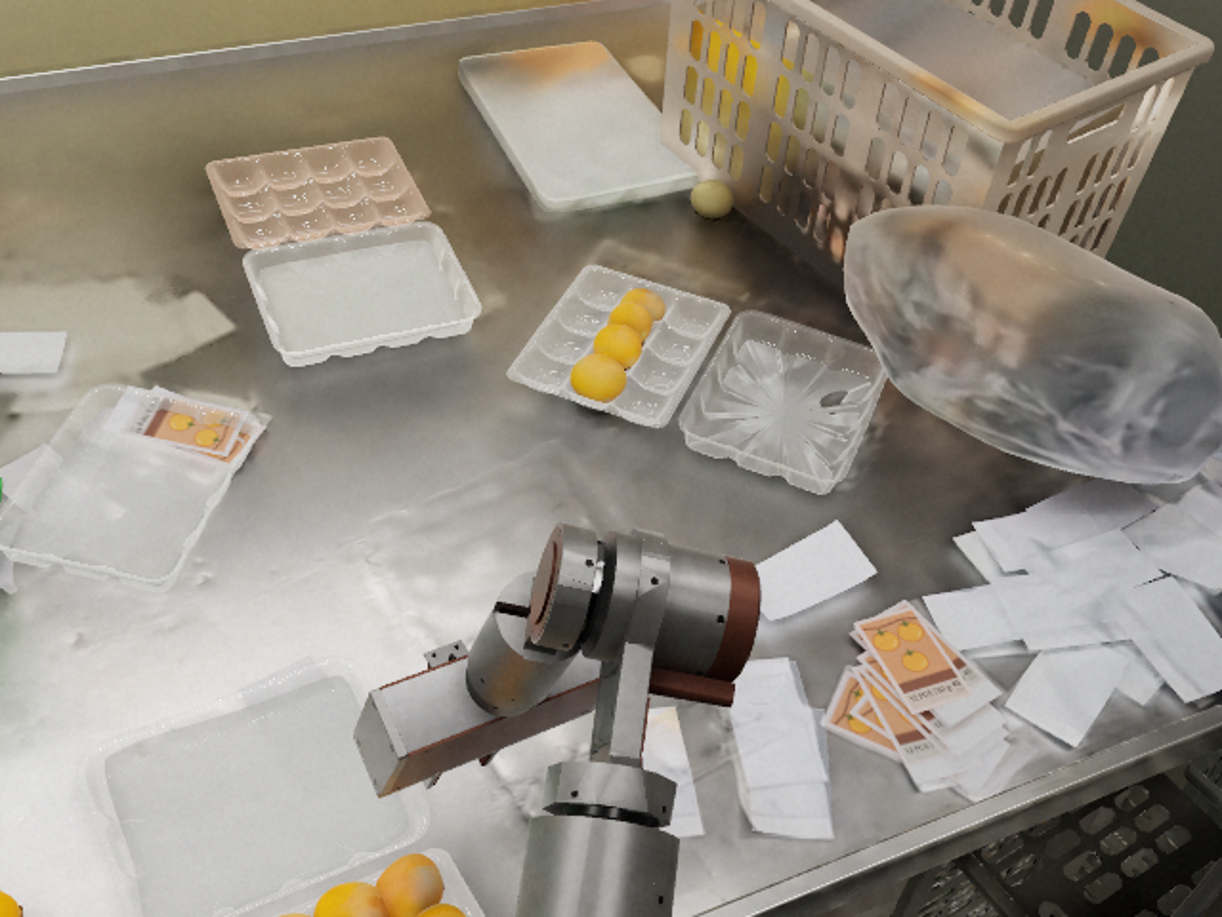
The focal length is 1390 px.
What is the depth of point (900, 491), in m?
1.314
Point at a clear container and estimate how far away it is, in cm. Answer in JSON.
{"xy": [764, 381], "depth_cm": 140.8}
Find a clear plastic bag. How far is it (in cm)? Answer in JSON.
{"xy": [934, 302], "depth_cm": 122.7}
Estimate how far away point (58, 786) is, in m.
1.018
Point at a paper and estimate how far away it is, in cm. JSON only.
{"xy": [1159, 539], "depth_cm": 129.4}
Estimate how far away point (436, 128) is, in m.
1.690
